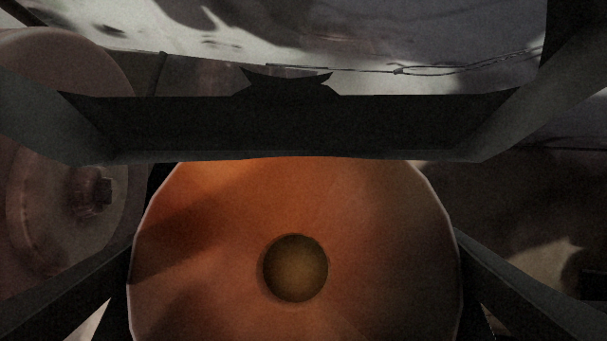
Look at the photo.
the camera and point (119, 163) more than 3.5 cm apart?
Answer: no
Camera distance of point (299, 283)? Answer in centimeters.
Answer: about 9.9 cm
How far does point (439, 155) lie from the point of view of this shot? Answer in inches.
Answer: about 0.7 in
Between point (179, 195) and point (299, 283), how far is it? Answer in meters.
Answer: about 0.043 m
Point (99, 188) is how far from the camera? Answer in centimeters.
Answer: about 16.8 cm
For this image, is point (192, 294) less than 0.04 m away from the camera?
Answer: no
